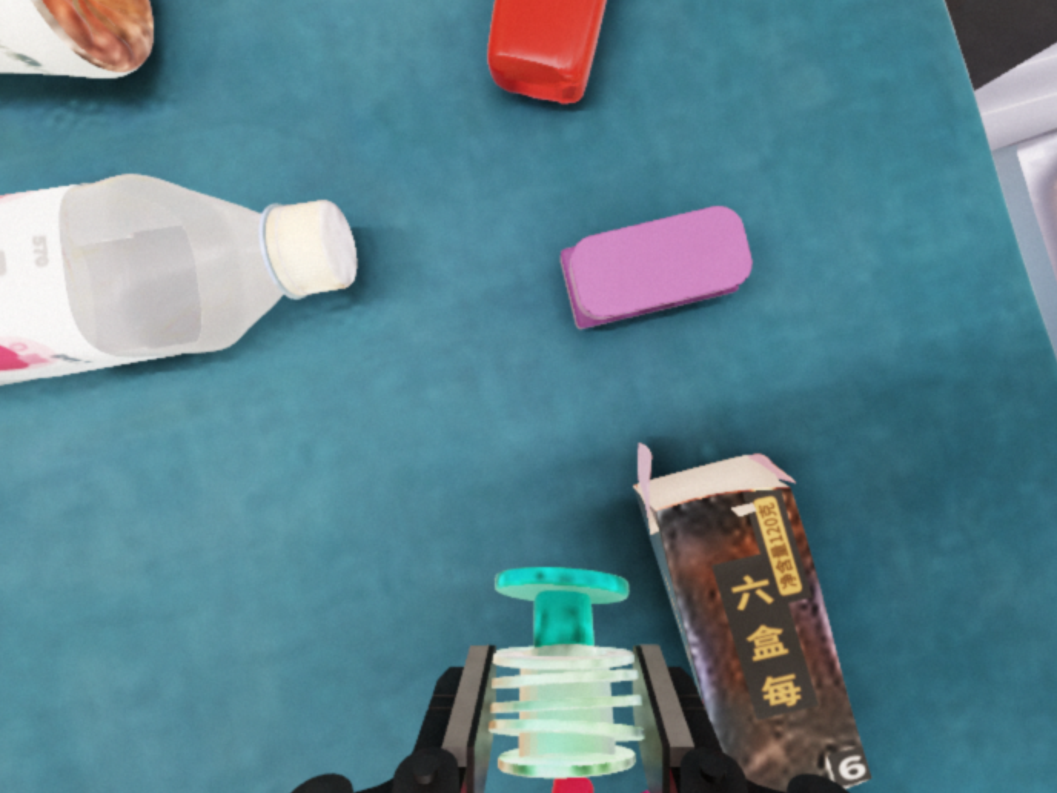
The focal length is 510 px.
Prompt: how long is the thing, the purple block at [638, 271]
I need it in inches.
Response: My estimate is 3 inches.

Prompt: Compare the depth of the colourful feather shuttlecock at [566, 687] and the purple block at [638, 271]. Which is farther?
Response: The purple block is farther.

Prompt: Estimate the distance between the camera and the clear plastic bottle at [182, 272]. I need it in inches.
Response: About 6 inches from the camera.

